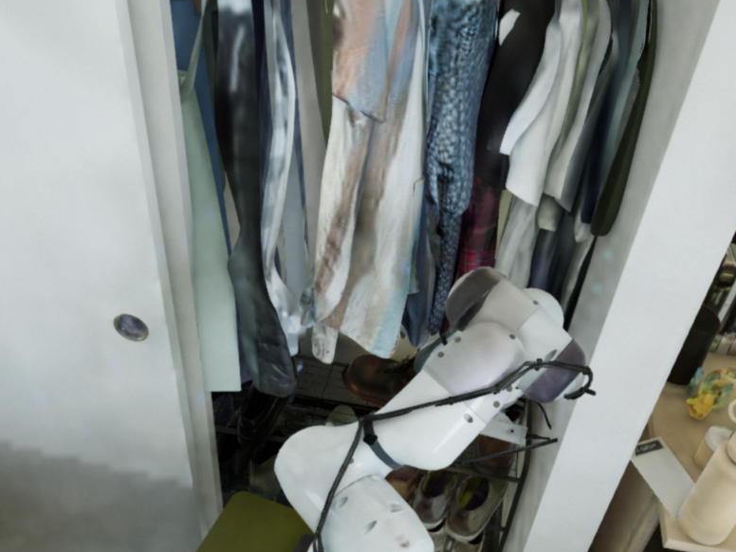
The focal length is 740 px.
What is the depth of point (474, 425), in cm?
92.0
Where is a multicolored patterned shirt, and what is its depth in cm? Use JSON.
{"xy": [393, 105], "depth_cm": 116.0}
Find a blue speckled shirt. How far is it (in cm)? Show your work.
Pixel: (463, 18)
Edge pixels: (427, 83), (482, 89)
Size in pixels = √((482 − 427)² + (89 − 83)²) = 55 px
Real size ≈ 9.0 cm
Distance from the camera = focal length × real size ÷ size in pixels = 740 × 9.0 ÷ 55 = 121.1 cm
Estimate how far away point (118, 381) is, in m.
1.441
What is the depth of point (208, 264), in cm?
132.1
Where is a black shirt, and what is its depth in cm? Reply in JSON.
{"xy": [514, 31], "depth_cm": 114.7}
